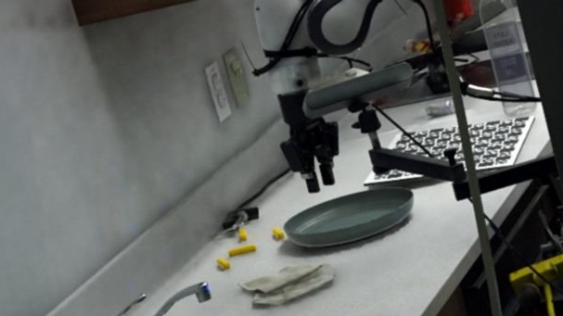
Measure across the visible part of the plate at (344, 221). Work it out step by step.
Physical size ≈ 23.9 cm
Edge pixels: (287, 236), (413, 200)
Size in the image = √((413 − 287)² + (236 − 200)²) = 131 px
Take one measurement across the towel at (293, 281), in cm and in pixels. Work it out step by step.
Physical size ≈ 14.7 cm
Edge pixels: (255, 296), (334, 266)
Size in the image = √((334 − 255)² + (296 − 266)²) = 85 px
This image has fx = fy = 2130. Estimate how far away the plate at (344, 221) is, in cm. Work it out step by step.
Depth = focal length × physical size ÷ size in the image = 2130 × 23.9 ÷ 131 = 388.6 cm
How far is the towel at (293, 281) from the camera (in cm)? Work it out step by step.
Depth = focal length × physical size ÷ size in the image = 2130 × 14.7 ÷ 85 = 368.4 cm
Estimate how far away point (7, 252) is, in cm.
344.8
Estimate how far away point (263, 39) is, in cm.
355.7
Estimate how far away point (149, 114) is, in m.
4.024
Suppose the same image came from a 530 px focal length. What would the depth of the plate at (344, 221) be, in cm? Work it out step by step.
Depth = focal length × physical size ÷ size in the image = 530 × 23.9 ÷ 131 = 96.7 cm
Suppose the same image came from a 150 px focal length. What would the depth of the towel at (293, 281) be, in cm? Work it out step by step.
Depth = focal length × physical size ÷ size in the image = 150 × 14.7 ÷ 85 = 25.9 cm
